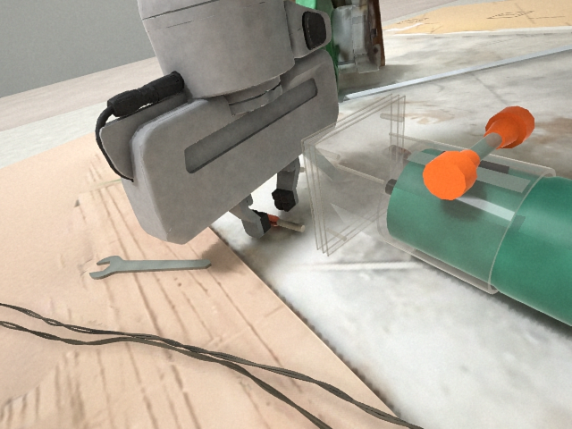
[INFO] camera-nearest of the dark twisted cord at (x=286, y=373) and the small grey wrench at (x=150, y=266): the dark twisted cord
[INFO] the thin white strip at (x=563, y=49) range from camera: 534 millimeters
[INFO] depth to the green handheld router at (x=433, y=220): 178 millimeters
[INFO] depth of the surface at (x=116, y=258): 274 millimeters
